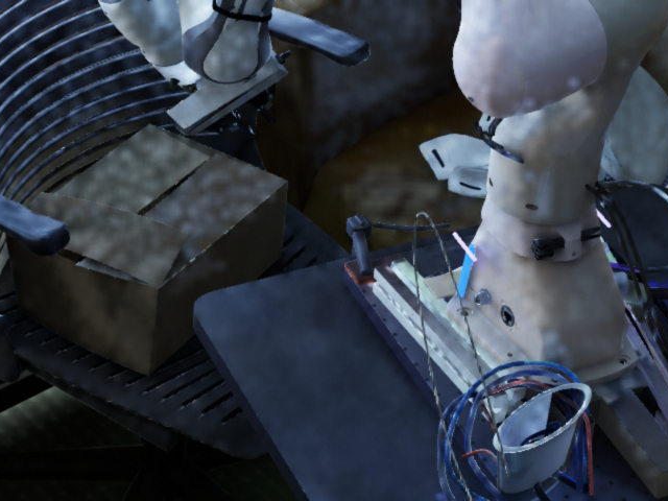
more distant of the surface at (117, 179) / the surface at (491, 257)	the surface at (117, 179)
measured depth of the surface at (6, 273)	2.83 m
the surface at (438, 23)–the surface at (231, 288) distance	0.91 m
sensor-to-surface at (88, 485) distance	3.17 m
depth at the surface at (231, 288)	2.38 m
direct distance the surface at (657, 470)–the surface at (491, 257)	0.28 m
